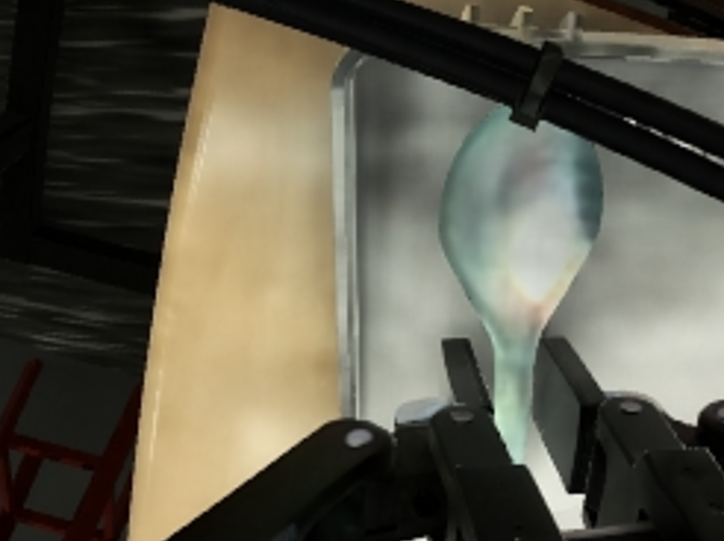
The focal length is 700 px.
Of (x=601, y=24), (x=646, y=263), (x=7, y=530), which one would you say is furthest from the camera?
(x=7, y=530)

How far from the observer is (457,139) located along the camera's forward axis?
0.142m

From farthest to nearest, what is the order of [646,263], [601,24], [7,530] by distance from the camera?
[7,530], [646,263], [601,24]

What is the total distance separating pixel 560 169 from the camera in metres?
0.139

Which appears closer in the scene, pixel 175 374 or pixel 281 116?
pixel 281 116

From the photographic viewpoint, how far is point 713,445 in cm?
11.2

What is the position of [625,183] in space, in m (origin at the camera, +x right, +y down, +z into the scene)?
(0.059, -0.019, 0.147)

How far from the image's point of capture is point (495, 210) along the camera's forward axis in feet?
0.481

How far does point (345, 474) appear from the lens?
10.4 cm

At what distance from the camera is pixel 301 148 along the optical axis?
0.474 feet

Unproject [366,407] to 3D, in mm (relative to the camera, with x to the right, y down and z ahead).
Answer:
(1, 35, 174)

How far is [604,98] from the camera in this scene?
0.086m

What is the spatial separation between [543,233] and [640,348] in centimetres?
4.6

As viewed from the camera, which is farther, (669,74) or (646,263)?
(646,263)

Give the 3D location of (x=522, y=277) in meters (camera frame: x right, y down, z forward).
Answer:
(0.036, 0.002, 0.154)

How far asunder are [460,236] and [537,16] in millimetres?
49

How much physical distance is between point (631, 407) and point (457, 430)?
0.034 m

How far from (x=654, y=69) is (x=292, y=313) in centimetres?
9.9

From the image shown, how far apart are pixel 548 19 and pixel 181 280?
10.0 centimetres

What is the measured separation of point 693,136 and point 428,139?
6.6cm

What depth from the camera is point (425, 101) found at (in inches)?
5.42

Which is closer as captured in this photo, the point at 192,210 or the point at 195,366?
the point at 192,210

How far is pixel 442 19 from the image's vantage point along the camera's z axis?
0.088m
